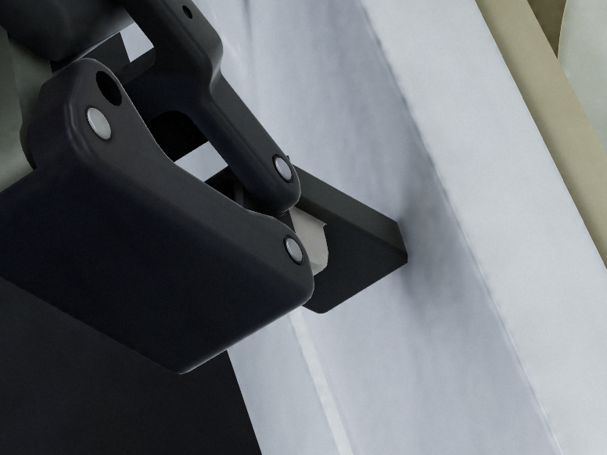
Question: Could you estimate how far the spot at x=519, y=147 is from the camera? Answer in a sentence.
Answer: The spot at x=519, y=147 has a depth from the camera of 44.2 cm.

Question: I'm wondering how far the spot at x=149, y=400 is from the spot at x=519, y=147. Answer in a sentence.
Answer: The estimated distance from the spot at x=149, y=400 to the spot at x=519, y=147 is 71.7 cm.

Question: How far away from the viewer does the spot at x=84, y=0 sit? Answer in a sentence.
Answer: In this image, the depth of the spot at x=84, y=0 is roughly 42.2 cm.

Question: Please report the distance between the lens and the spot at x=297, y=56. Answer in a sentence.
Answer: The spot at x=297, y=56 appears at a camera distance of 54.8 cm.

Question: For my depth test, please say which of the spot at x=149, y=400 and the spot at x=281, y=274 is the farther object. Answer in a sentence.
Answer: Between the spot at x=149, y=400 and the spot at x=281, y=274, the object deeper in the scene is the spot at x=149, y=400.

